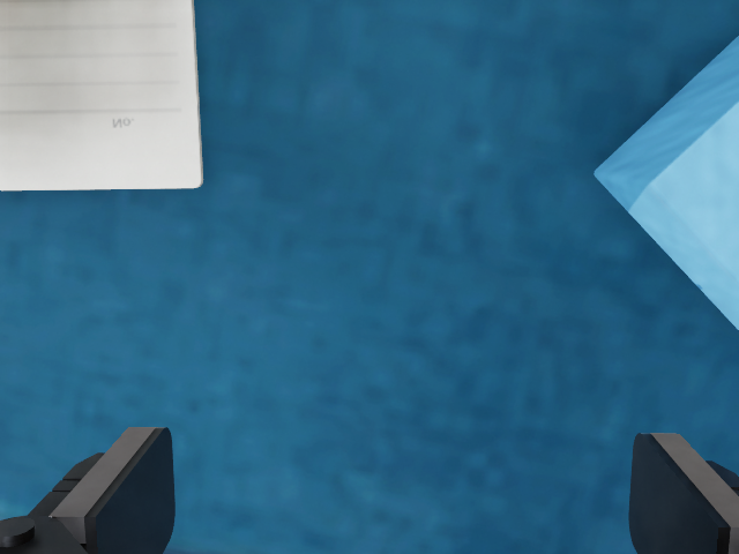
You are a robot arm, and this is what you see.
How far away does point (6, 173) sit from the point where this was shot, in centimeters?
Depth: 23.9 cm.
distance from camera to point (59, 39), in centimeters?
I'd say 23.2 cm.
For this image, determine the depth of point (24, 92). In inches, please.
Maybe 9.2 in.
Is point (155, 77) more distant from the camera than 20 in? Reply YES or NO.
NO.
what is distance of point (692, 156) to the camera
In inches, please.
That's 7.2 in.
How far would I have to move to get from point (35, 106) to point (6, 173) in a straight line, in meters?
It's about 0.023 m.
